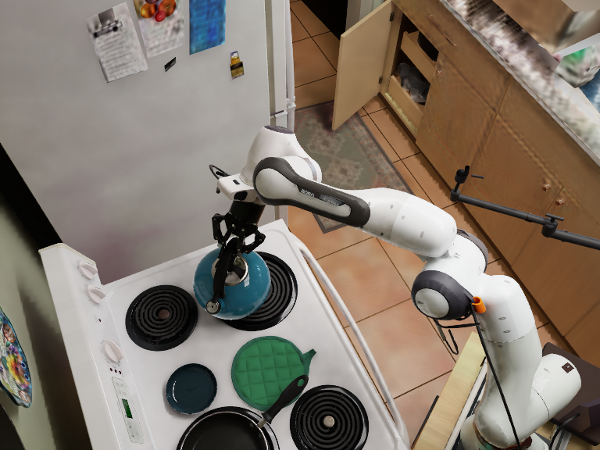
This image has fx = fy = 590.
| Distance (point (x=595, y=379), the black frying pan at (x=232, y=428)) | 0.99 m |
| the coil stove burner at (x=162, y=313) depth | 1.58 m |
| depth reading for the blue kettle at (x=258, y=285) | 1.50 m |
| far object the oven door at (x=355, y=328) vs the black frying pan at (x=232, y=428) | The oven door |
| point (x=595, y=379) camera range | 1.60 m |
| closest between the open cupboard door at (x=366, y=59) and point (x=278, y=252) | Point (x=278, y=252) |
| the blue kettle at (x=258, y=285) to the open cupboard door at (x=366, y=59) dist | 1.72 m |
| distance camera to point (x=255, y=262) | 1.52 m |
